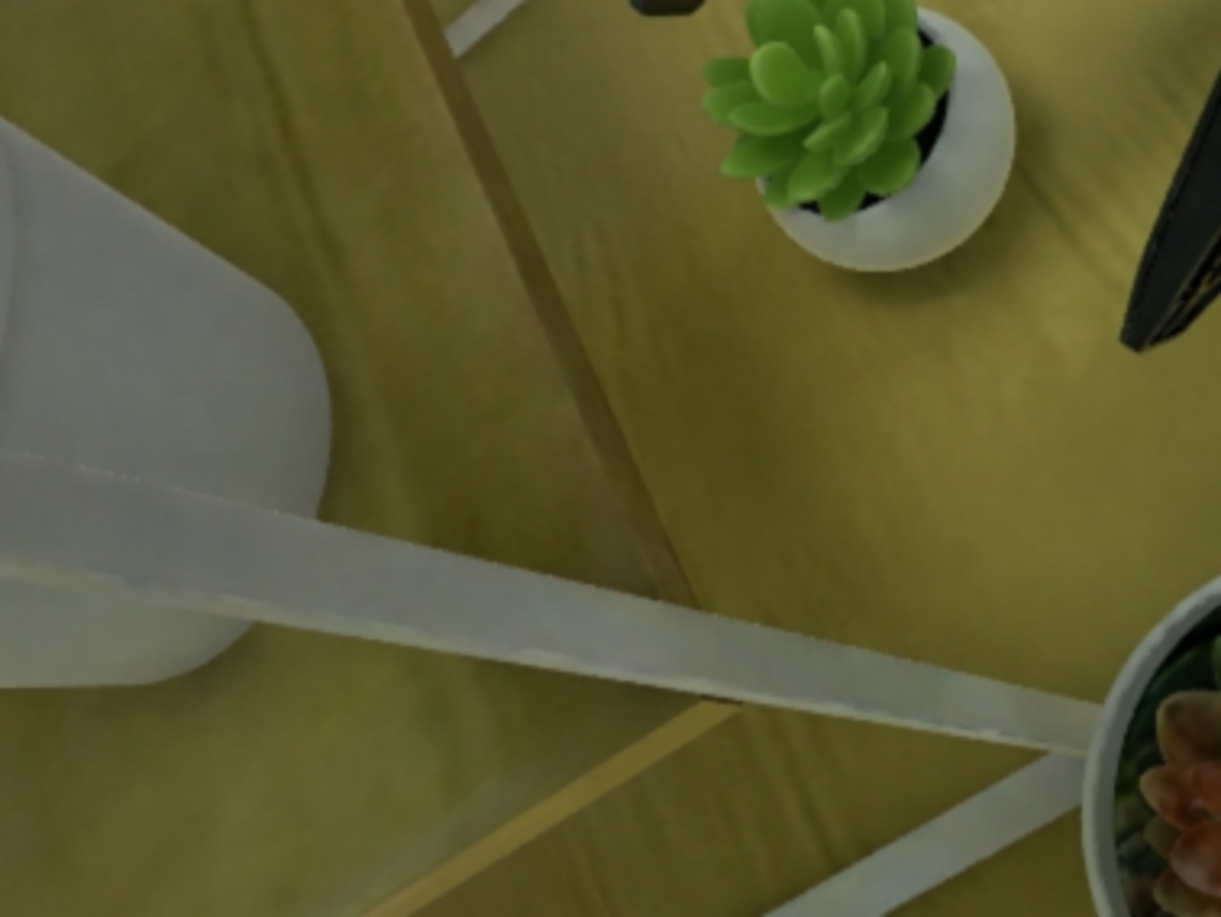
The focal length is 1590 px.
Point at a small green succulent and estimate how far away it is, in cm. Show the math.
Location: (912, 153)
Endpoints: (749, 36), (987, 216)
Size in the image = √((987 - 749)² + (216 - 36)²) = 298 px
True size ≈ 6.9 cm
Distance from the camera = focal length · true size / size in the image = 1590 · 6.9 / 298 = 36.8 cm
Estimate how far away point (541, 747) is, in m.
0.219
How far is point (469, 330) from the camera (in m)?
0.248
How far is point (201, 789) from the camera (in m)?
0.247
